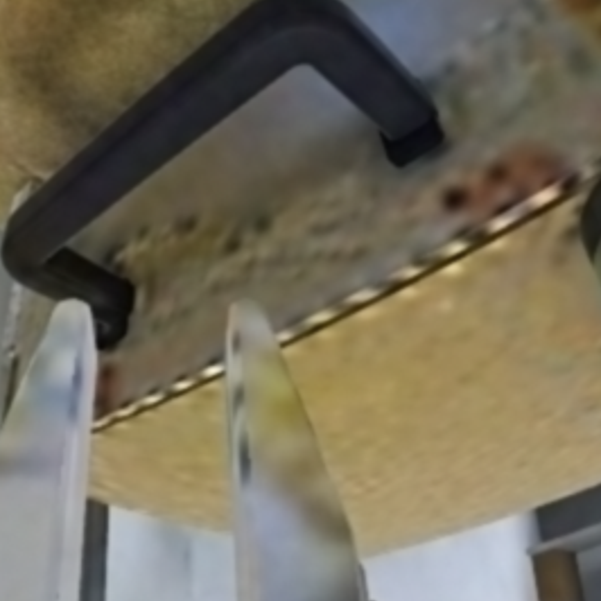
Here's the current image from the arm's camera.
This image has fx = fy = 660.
As far as I can tell, the point at <437, 102> is twenty-six centimetres from the camera.
As far as I can tell, the point at <5, 143> is forty-two centimetres from the camera.
As far as I can tell, the point at <238, 177> is thirty-three centimetres from the camera.
